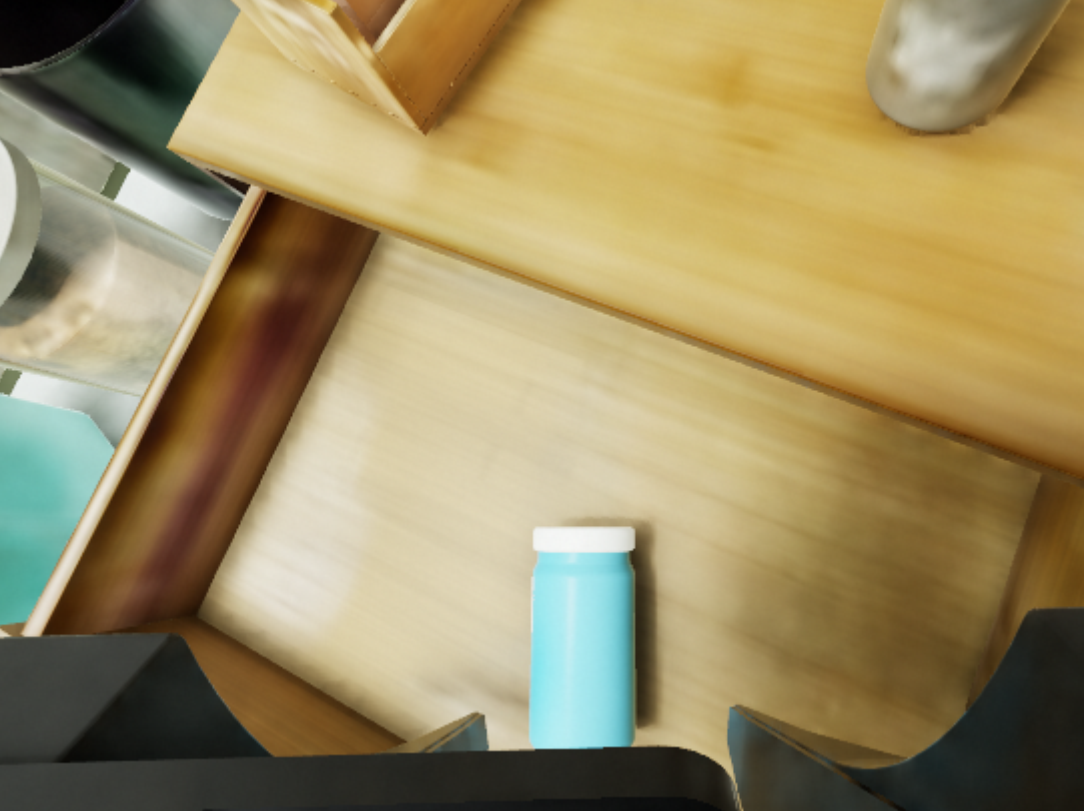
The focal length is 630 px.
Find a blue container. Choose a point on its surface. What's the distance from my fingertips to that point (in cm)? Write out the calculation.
Where the fingertips would meet: pixel (607, 724), depth ≈ 14.6 cm
Blue container: pixel (580, 589), depth ≈ 24.3 cm
Ahead = object depth - fingertip depth = 24.3 - 14.6 = 9.7 cm
Right of the fingertips ≈ -0.9 cm
Down from the fingertips ≈ 0.0 cm
Total distance = √(ahead² + right² + down²) = √(9.7² + (-0.9)² + 0.0²) = 9.7 cm
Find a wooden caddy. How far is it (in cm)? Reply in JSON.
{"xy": [457, 29], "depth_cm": 21.6}
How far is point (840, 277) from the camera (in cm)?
19.1
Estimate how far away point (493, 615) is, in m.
0.289
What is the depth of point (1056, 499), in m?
0.238
